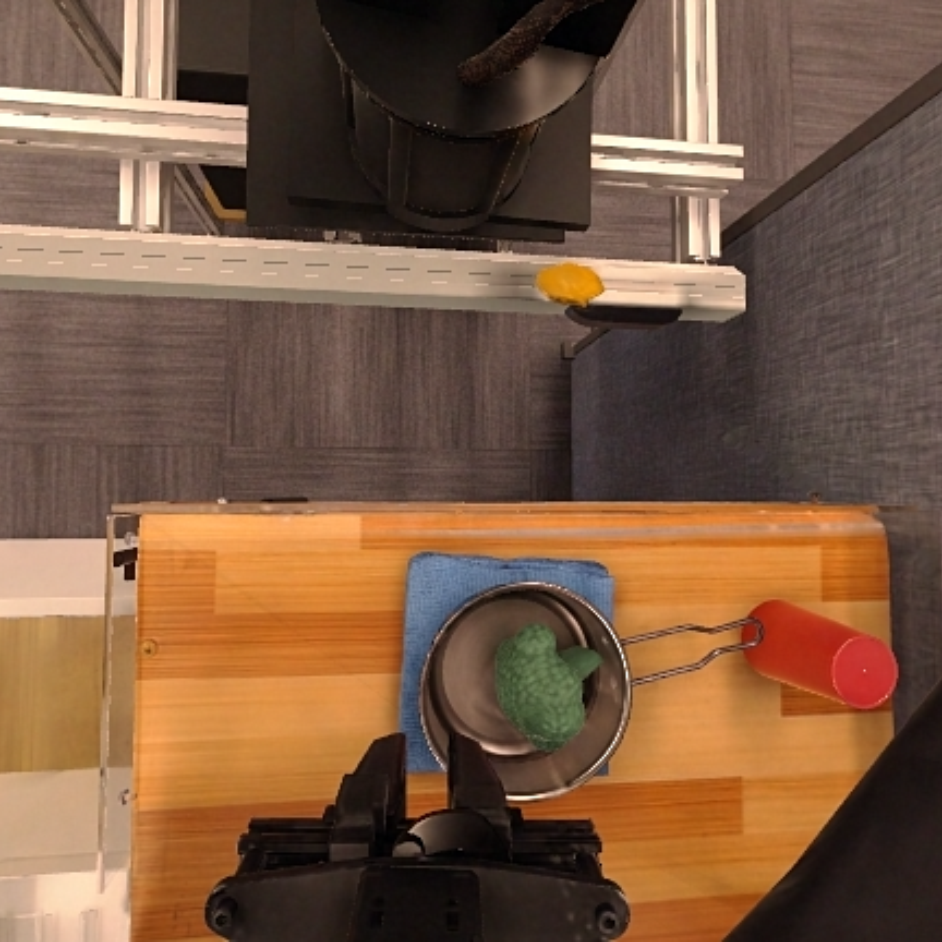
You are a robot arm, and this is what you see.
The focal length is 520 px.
* **side shift to align with the red cup seen at [873, 672]:** Right by 196 millimeters.
* **finger-to-green toy broccoli seen at [537, 679] gap:** 56 millimeters.
* **side shift to align with the spot at [188, 112]:** Left by 120 millimeters.
